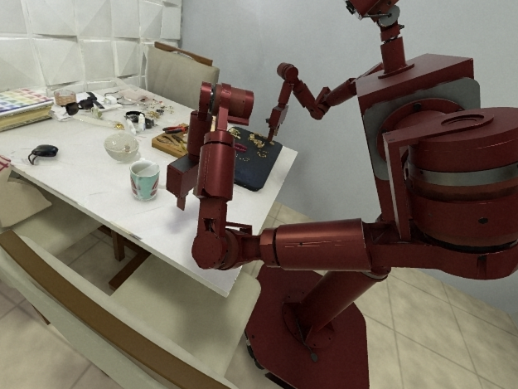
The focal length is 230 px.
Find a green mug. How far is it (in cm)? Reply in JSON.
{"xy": [148, 180], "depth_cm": 65.0}
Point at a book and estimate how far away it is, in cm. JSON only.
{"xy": [35, 99], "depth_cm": 89.0}
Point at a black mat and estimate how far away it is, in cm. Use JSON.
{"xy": [259, 169], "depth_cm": 95.2}
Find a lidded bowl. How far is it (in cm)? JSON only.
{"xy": [122, 138], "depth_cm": 79.1}
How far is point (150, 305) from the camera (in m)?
0.73
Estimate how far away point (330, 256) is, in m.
0.31
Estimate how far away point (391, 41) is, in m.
0.48
